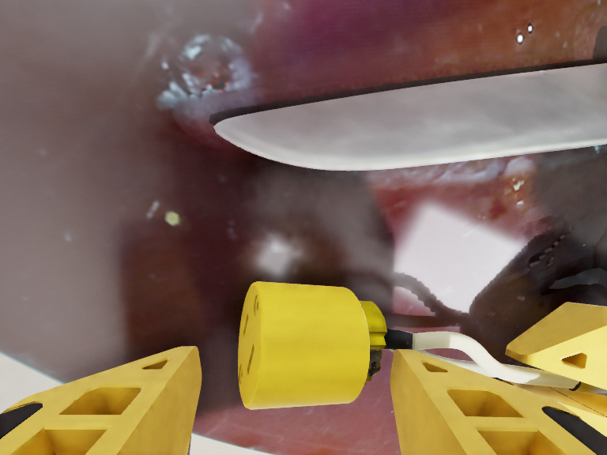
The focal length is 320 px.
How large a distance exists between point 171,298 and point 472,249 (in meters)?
0.105

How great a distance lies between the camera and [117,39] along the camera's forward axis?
76 mm

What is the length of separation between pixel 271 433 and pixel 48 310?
8.2cm

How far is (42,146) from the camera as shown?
0.254 feet

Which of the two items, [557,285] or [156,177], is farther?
[557,285]

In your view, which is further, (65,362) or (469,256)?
(469,256)

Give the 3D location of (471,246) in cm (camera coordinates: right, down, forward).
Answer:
(6.2, 0.7, 11.8)

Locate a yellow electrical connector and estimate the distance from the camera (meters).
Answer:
[291,330], 0.074 meters

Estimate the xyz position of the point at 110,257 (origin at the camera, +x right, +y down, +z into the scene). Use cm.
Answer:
(-5.3, 0.8, 8.7)

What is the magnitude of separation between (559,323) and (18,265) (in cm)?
16.6

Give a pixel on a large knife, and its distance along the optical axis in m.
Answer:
[394,122], 0.086 m

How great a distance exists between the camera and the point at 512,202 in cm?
11.8

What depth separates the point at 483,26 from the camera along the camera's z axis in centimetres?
10.0

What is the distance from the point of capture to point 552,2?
0.341 ft

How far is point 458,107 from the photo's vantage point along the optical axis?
0.090m

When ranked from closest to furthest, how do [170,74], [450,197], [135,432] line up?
[135,432] < [170,74] < [450,197]

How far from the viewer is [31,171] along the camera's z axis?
78 millimetres

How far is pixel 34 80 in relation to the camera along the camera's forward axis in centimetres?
7.4

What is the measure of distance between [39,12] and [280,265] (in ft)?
0.277
